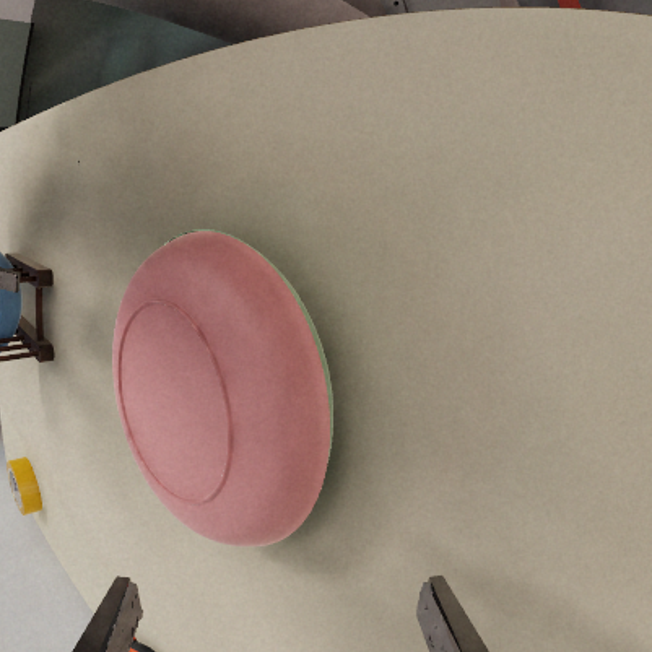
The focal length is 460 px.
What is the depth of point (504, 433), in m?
0.17
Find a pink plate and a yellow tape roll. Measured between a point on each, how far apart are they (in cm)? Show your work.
Pink plate: pixel (230, 386), depth ≈ 21.0 cm
Yellow tape roll: pixel (23, 478), depth ≈ 74.7 cm
Difference across the image ≈ 51.5 cm
Depth difference = 74.7 − 21.0 = 53.7 cm
Straight-line distance = √(difference across the image² + depth difference²) = √(51.5² + 53.7²) = 74.4 cm
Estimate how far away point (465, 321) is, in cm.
18.3
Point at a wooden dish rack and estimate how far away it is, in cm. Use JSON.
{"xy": [26, 330], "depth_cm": 60.2}
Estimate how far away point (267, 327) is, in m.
0.20
